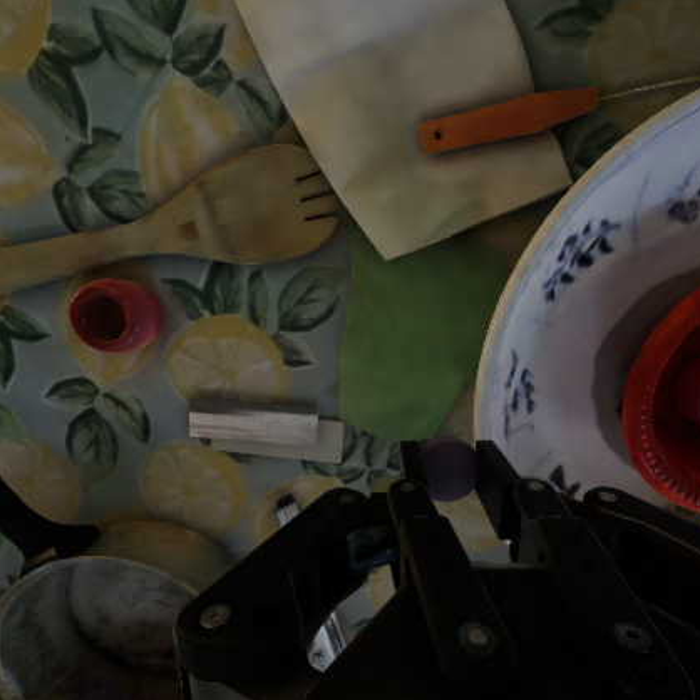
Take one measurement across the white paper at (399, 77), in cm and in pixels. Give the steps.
Actual span: about 13.5 cm
Opposite edges: (293, 120), (517, 30)
Span in pixels = sqrt((517 - 293)^2 + (120 - 30)^2) = 241 px
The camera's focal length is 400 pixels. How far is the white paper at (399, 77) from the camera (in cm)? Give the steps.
Depth = focal length * actual span / span in pixels = 400 * 13.5 / 241 = 22.4 cm
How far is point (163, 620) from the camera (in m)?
0.325
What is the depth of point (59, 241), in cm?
24.8
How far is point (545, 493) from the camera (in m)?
0.118
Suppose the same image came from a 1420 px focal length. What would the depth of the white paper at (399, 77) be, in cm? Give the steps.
Depth = focal length * actual span / span in pixels = 1420 * 13.5 / 241 = 79.5 cm
